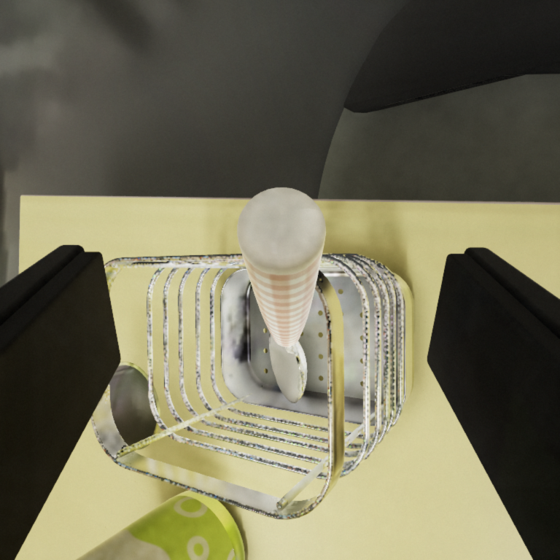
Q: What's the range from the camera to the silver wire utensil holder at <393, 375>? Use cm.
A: Around 16.4cm
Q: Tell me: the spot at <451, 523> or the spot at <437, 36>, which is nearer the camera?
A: The spot at <451, 523>
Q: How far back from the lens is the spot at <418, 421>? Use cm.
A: Around 20.2cm
